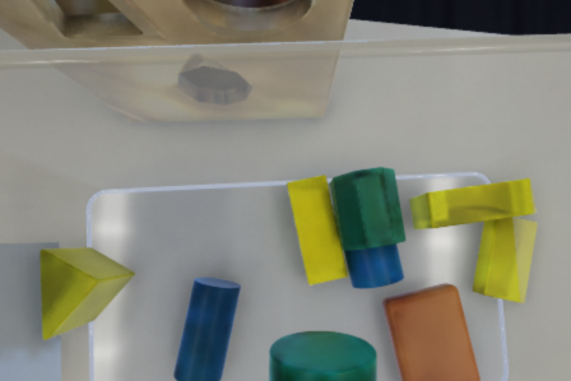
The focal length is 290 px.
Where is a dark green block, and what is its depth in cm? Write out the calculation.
Location: (380, 213)
Endpoints: (360, 169), (373, 246)
Span in the image = √((373 - 360)² + (246 - 169)²) = 78 px
Physical span ≈ 4.5 cm
Depth = focal length × physical span / span in the image = 290 × 4.5 / 78 = 16.7 cm
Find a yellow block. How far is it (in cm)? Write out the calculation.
Location: (483, 205)
Endpoints: (469, 186), (474, 222)
Span in the image = √((474 - 469)² + (222 - 186)²) = 36 px
Physical span ≈ 2.2 cm
Depth = focal length × physical span / span in the image = 290 × 2.2 / 36 = 17.7 cm
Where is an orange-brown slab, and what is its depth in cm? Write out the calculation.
Location: (445, 339)
Endpoints: (392, 351), (468, 332)
Span in the image = √((468 - 392)² + (351 - 332)²) = 78 px
Physical span ≈ 5.0 cm
Depth = focal length × physical span / span in the image = 290 × 5.0 / 78 = 18.6 cm
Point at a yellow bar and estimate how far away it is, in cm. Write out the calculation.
Location: (329, 263)
Endpoints: (305, 178), (328, 281)
Span in the image = √((328 - 305)² + (281 - 178)²) = 106 px
Physical span ≈ 6.5 cm
Depth = focal length × physical span / span in the image = 290 × 6.5 / 106 = 17.8 cm
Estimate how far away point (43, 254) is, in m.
0.158
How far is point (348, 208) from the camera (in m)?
0.171
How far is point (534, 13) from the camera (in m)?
1.023
